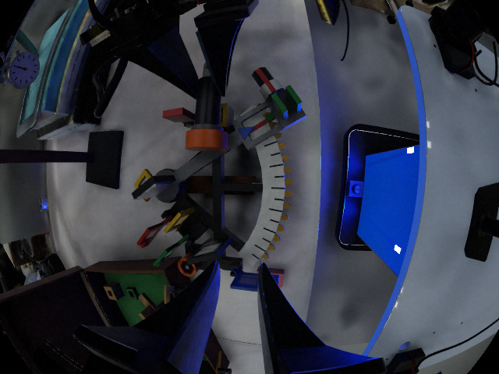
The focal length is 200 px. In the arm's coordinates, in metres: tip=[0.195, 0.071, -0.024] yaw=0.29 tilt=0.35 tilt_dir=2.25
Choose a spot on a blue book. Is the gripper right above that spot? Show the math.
Blue book: at (47, 104)
Spot straight below the gripper: (258, 234)
Gap right in the picture ≈ -0.304 m
Gap up in the picture ≈ 0.165 m
Picture right, in the arm's axes = (cos(yaw), sin(yaw)) = (cos(0.29), sin(0.29)) = (0.958, 0.286)
Picture up, in the arm's axes = (-sin(yaw), cos(yaw)) = (-0.286, 0.958)
Move = gap right × picture right + gap up × picture up = -0.304 × (0.958, 0.286) + 0.165 × (-0.286, 0.958) = (-0.338, 0.071) m
New position = tip + move = (0.195, 0.071) + (-0.338, 0.071) = (-0.143, 0.142) m
Length of the move = √((-0.338)² + 0.071²) = 0.345 m
Lined up (within 0.02 m)? 0.345 ≥ 0.02, so no
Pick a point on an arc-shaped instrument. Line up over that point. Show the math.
Arc-shaped instrument: at (193, 220)
Spot straight below the gripper: (258, 234)
Gap right in the picture ≈ -0.061 m
Gap up in the picture ≈ 0.009 m
Picture right, in the arm's axes = (cos(yaw), sin(yaw)) = (cos(0.29), sin(0.29)) = (0.958, 0.286)
Picture up, in the arm's axes = (-sin(yaw), cos(yaw)) = (-0.286, 0.958)
Move = gap right × picture right + gap up × picture up = -0.061 × (0.958, 0.286) + 0.009 × (-0.286, 0.958) = (-0.061, -0.009) m
New position = tip + move = (0.195, 0.071) + (-0.061, -0.009) = (0.134, 0.062) m
Length of the move = √((-0.061)² + (-0.009)²) = 0.062 m
Lined up before the move (within 0.02 m)? 0.062 ≥ 0.02, so no
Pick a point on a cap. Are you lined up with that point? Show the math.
Cap: at (216, 139)
Spot straight below the gripper: (258, 234)
Gap right in the picture ≈ -0.025 m
Gap up in the picture ≈ 0.076 m
Picture right, in the arm's axes = (cos(yaw), sin(yaw)) = (cos(0.29), sin(0.29)) = (0.958, 0.286)
Picture up, in the arm's axes = (-sin(yaw), cos(yaw)) = (-0.286, 0.958)
Move = gap right × picture right + gap up × picture up = -0.025 × (0.958, 0.286) + 0.076 × (-0.286, 0.958) = (-0.046, 0.066) m
New position = tip + move = (0.195, 0.071) + (-0.046, 0.066) = (0.149, 0.137) m
Length of the move = √((-0.046)² + 0.066²) = 0.080 m
Lined up (within 0.02 m)? 0.080 ≥ 0.02, so no
